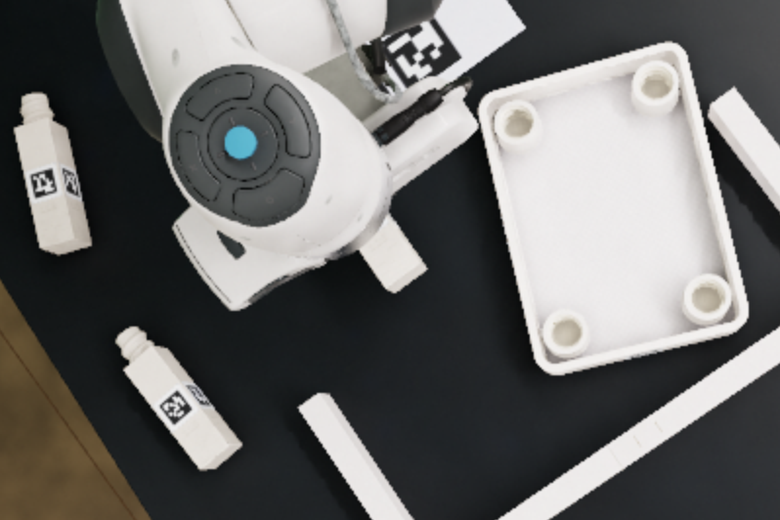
Q: Looking at the picture, what's the actual width of the white rectangular slab at (558, 155), in inches? Tell me briefly.
A: Close to 5.9 in.
Q: Looking at the picture, what's the actual width of the white block at (57, 192), in inches? Tell me briefly.
A: Close to 1.5 in.
Q: how big is the white rectangular slab at (558, 155) lengthwise
I need it in inches. Tell me briefly.
A: 8.4 in, roughly.
